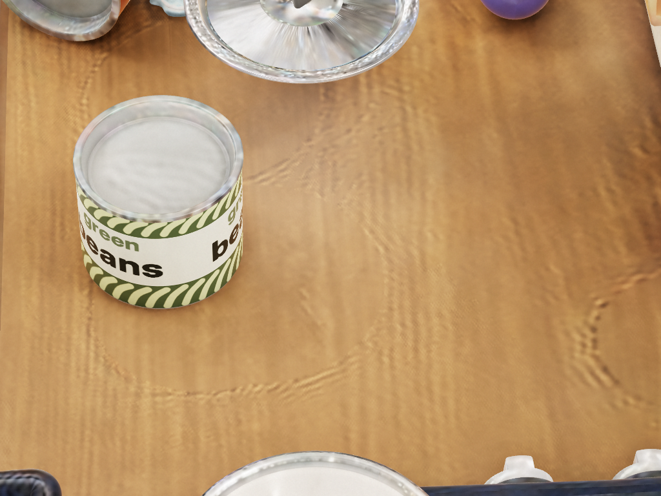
1. If I'm looking through this camera, how far away is pixel column 418, row 323 in centimetres? Answer in JSON.
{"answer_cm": 101.7}
2. Give me the depth of pixel column 597, row 299. Use centimetres. Answer in JSON.
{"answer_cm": 102.7}
3. Less than 200 cm from the camera: is that where pixel column 501, row 211 is? Answer in JSON.
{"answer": true}
